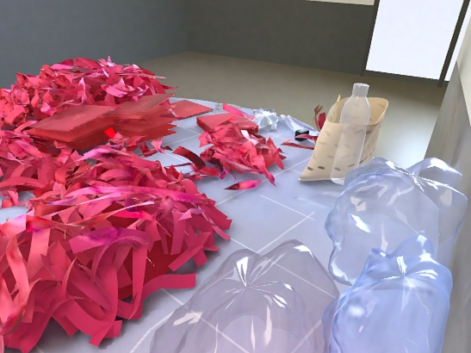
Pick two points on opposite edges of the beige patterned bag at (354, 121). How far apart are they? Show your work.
Real size ≈ 21.1 cm
Endpoints: (330, 179), (368, 88)
Size in the image = √((368 - 330)² + (179 - 88)²) = 99 px
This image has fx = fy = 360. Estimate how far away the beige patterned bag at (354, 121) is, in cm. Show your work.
Depth = focal length · real size / size in the image = 360 · 21.1 / 99 = 76.7 cm
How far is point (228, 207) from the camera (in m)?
0.717
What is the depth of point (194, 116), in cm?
117.3
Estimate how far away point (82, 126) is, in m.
0.837
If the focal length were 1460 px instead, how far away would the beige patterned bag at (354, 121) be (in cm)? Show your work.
Depth = focal length · real size / size in the image = 1460 · 21.1 / 99 = 311.2 cm
